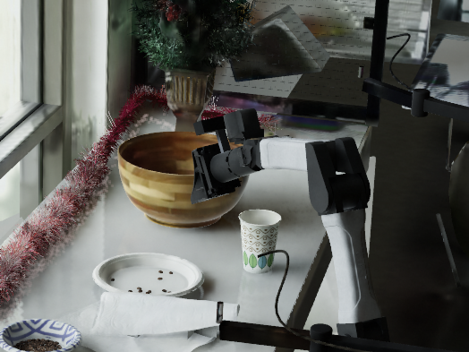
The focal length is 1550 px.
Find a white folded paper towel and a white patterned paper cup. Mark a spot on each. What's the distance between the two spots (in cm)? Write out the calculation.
White folded paper towel: pixel (140, 342), depth: about 287.4 cm
White patterned paper cup: pixel (255, 230), depth: about 315.9 cm
Gap across the image: about 29.2 cm
Depth gap = 315.9 - 287.4 = 28.5 cm
Distance = sqrt(gap across the image^2 + depth gap^2) = sqrt(29.2^2 + 28.5^2) = 40.8 cm
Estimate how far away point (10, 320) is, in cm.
293.4
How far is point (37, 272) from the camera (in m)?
3.146
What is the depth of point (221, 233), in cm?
340.0
